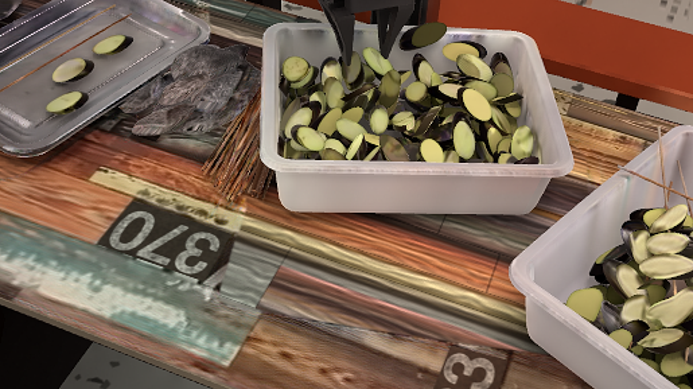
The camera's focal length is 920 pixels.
estimated depth of the eggplant slice at 464,127 = 99.0cm
estimated depth of the steel tray at 160,42 = 115.7cm
estimated depth of the crumpled grey rag at 186,107 = 105.8cm
estimated depth of point 655,384 = 73.5cm
estimated depth of point 144,93 = 107.8cm
estimated depth of point 304,2 = 180.4cm
the crumpled grey rag at 186,107 ↔ the eggplant slice at 464,127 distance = 32.1cm
